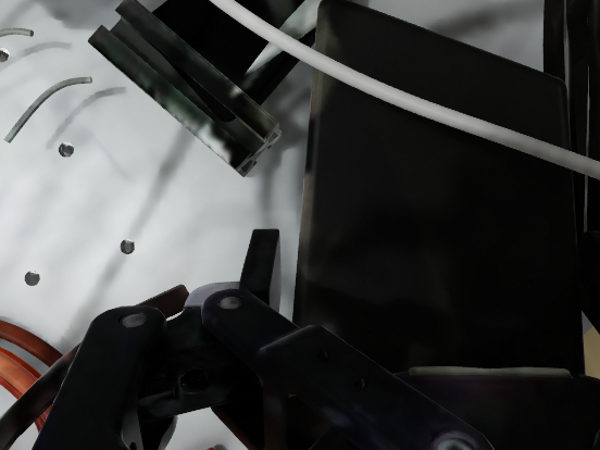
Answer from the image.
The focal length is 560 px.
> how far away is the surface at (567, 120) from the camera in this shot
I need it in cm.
Estimated at 14.7 centimeters.
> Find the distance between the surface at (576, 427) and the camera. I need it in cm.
Depth: 8.7 centimeters.
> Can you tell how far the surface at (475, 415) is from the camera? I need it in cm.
9.0 centimeters or so.
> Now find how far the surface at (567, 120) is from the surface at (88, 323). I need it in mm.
My estimate is 164 millimeters.
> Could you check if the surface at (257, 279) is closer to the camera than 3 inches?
no
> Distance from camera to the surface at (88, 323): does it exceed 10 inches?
no
